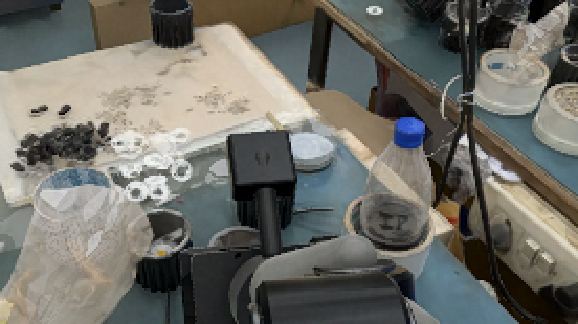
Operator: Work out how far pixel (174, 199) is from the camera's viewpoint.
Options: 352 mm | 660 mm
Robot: 660 mm
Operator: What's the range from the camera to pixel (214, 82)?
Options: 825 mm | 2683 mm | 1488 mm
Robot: 825 mm
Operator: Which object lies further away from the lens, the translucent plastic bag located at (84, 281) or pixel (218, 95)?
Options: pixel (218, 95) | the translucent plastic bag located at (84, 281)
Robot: pixel (218, 95)
